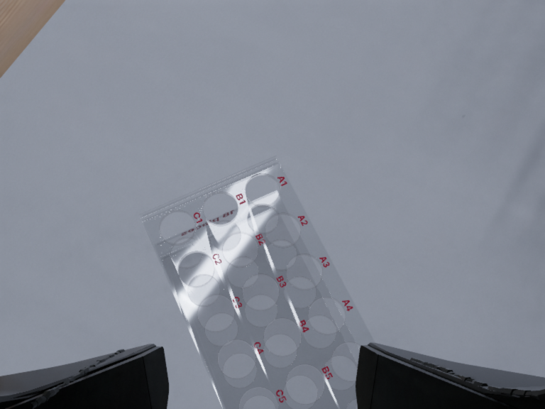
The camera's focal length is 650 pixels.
<question>If I'm looking through this camera, how far away is pixel (367,62), in cm? Number only.</question>
<answer>44.5</answer>
<question>Estimate, in the real 3D scene, the distance from pixel (321,195) to the clear plastic tube rack near (288,307). Use cm. Number only.</question>
<answer>11.7</answer>
<question>Is the clear plastic tube rack near (288,307) farther from the camera than pixel (526,302), or is it the other way around?</question>
<answer>pixel (526,302)</answer>
<question>How much distance separates the camera from pixel (540,189), in cm? Number only.</question>
<answer>41.2</answer>
